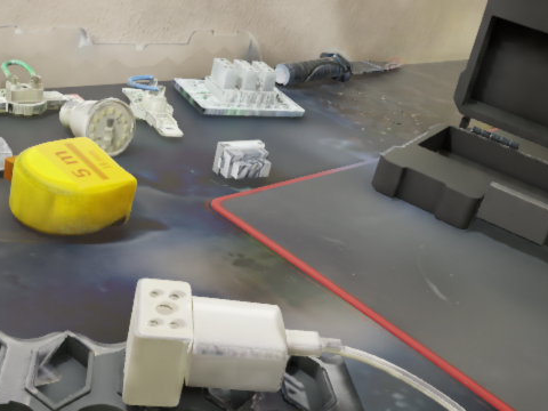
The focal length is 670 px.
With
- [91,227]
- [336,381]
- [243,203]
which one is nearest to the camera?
[336,381]

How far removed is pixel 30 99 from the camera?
0.552m

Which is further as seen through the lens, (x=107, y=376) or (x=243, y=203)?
(x=243, y=203)

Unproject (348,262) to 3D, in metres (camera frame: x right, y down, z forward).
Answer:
(0.051, 0.039, 0.455)

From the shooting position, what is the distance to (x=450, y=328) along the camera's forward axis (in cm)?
41.1

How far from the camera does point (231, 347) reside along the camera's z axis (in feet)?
0.807

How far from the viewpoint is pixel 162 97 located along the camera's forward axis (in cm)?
59.2

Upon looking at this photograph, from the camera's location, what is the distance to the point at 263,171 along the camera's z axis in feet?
1.762

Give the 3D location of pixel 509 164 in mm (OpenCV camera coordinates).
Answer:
(238, -41, 668)

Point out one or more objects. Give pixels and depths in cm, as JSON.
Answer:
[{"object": "led bulb", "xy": [113, 128], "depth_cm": 51.8}, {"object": "white plug adapter", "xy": [195, 346], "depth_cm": 24.3}, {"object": "yellow tape measure", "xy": [59, 201], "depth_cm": 39.4}]

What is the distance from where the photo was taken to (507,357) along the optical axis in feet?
1.301

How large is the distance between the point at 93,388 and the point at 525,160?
52.5 centimetres

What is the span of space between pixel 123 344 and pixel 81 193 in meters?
0.137

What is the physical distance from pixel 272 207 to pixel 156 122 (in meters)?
0.142

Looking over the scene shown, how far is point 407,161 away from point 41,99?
12.10 inches

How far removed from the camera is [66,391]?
26.7cm

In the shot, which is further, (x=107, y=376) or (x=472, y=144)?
(x=472, y=144)

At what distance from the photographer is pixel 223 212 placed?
1.567ft
